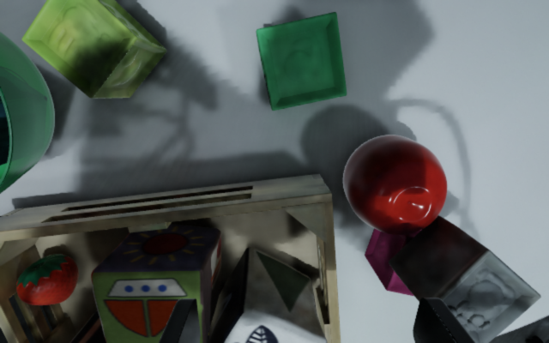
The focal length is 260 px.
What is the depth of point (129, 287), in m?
0.19
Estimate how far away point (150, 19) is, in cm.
21.8
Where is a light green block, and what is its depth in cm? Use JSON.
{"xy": [117, 57], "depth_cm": 17.6}
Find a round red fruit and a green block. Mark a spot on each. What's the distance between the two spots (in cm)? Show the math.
Round red fruit: pixel (397, 202), depth ≈ 18.7 cm
Green block: pixel (310, 48), depth ≈ 18.0 cm
Gap across the image ≈ 12.3 cm
Depth gap = 18.7 - 18.0 = 0.7 cm
Total distance = √(gap across the image² + depth gap²) = √(12.3² + 0.7²) = 12.3 cm
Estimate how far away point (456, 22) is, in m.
0.22
